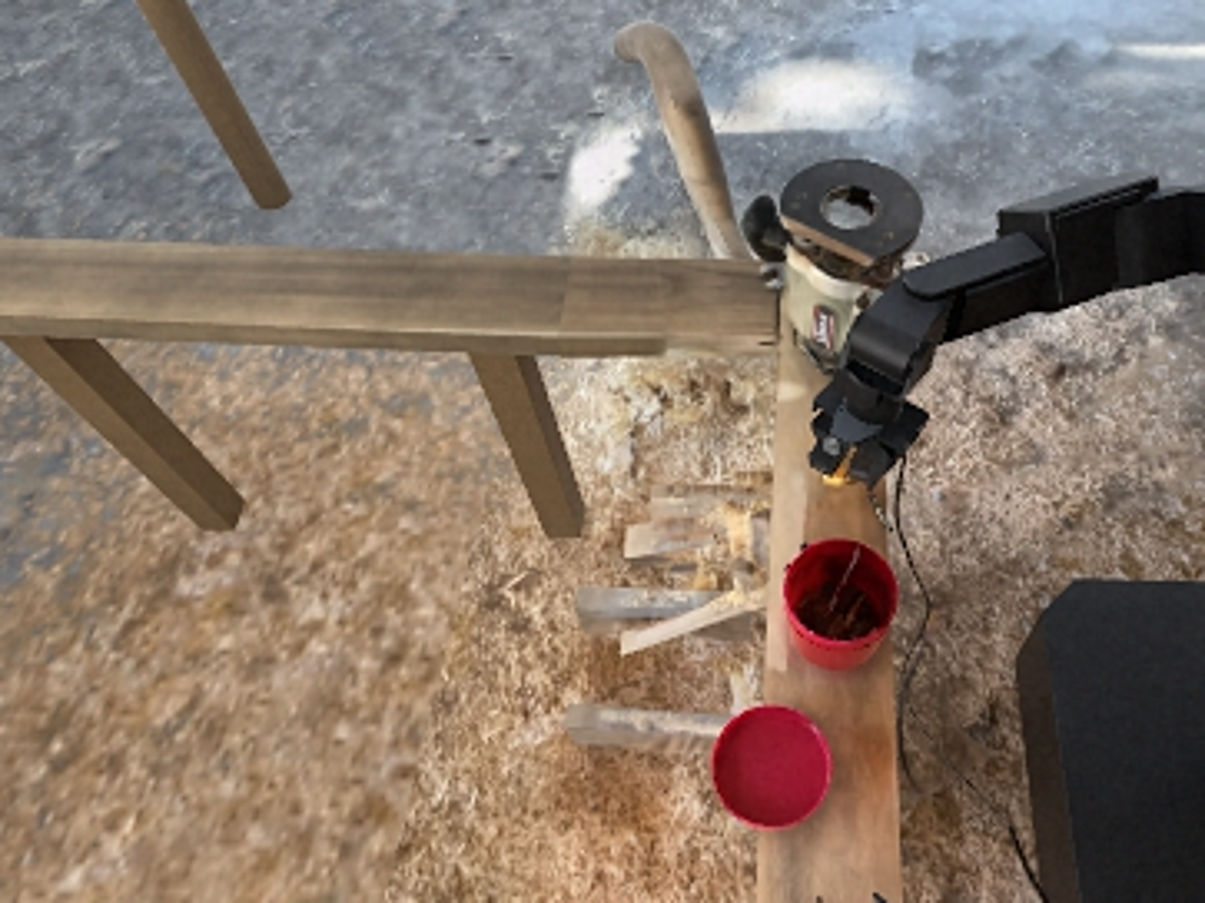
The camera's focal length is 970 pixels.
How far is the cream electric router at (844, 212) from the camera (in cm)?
115.7
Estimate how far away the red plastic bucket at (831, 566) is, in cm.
101.5
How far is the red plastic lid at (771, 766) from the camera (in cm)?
94.7
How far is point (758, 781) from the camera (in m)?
0.966
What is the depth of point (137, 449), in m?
1.677
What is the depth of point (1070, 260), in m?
0.944
